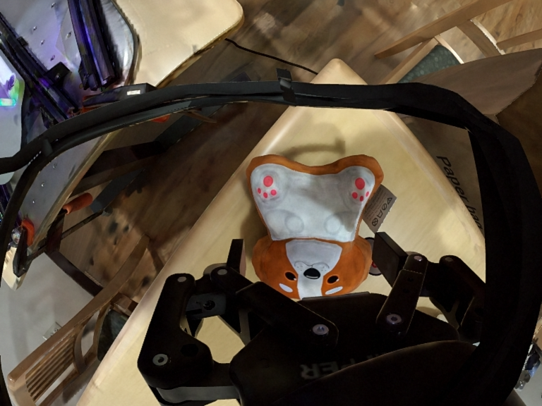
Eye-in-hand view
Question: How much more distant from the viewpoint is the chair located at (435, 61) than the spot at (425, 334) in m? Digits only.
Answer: 0.383

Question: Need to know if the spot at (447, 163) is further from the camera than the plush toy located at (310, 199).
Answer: yes

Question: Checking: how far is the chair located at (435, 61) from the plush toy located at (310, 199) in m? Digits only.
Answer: 0.571

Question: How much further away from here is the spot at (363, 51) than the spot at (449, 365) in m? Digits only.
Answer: 0.817

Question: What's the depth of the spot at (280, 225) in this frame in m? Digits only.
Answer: 0.183

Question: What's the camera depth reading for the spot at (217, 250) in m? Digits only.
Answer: 0.245

